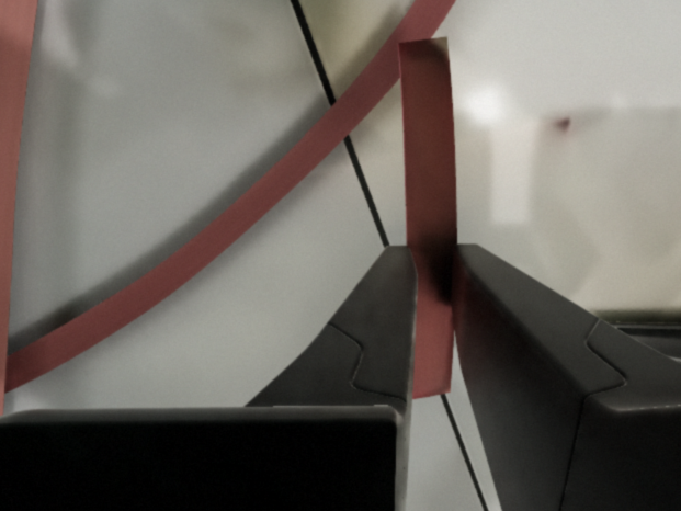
From the camera's point of view, is the surface at (218, 170) more than 26 centimeters away? Yes or no?
No
From the camera's point of view, is the surface at (655, 127) more than 8 centimeters away? Yes or no?
Yes
From the camera's point of view, is the surface at (666, 152) more than 7 centimeters away? Yes or no?
Yes
From the camera's point of view, is the surface at (150, 396) more than 30 centimeters away? Yes or no?
No
From the camera's point of view, is the surface at (138, 113) more than 30 centimeters away? Yes or no?
No
